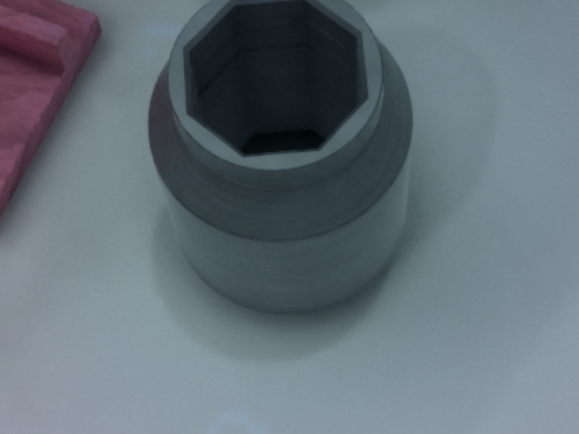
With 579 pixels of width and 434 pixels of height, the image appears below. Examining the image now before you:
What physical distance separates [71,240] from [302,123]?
0.190 ft

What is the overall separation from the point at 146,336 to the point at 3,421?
35mm

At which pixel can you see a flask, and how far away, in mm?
(288, 83), 303 mm

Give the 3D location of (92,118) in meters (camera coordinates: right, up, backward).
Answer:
(-0.046, 0.023, -0.335)

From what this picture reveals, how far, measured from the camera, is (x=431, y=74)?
336mm

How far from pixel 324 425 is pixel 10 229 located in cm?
8.4

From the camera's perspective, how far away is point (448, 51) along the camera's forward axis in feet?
1.109

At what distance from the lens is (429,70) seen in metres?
0.336

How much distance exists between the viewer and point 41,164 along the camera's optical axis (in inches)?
13.03

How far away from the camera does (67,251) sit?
32.2 centimetres

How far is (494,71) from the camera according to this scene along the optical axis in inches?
13.20

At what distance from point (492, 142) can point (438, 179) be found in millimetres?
15

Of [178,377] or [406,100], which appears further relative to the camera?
[178,377]

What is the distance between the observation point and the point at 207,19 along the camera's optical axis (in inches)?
10.68

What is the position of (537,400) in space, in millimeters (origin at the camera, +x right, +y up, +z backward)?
(52, -38, -304)

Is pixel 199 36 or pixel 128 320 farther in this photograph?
pixel 128 320

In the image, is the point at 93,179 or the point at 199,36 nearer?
the point at 199,36

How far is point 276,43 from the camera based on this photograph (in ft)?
0.945
